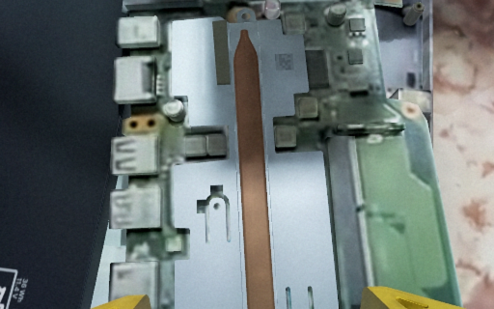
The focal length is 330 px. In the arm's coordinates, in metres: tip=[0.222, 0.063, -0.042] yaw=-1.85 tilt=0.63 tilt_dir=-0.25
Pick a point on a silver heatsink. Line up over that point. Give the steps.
Silver heatsink: at (222, 79)
Going straight down, the gripper lands at: (255, 301)
Gap right in the image ≈ -0.009 m
Gap up in the image ≈ 0.071 m
Image right, in the arm's axes = (cos(yaw), sin(yaw)) = (cos(-1.85), sin(-1.85)) = (-0.276, -0.961)
Image up, in the arm's axes = (-sin(yaw), cos(yaw)) = (0.961, -0.276)
Move = gap right × image right + gap up × image up = -0.009 × (-0.276, -0.961) + 0.071 × (0.961, -0.276) = (0.071, -0.011) m
Target = tip + move = (0.222, 0.063) + (0.071, -0.011) = (0.293, 0.052) m
Distance to move = √(0.071² + (-0.011)²) = 0.072 m
Lined up to begin with (within 0.02 m)? 0.072 ≥ 0.02, so no
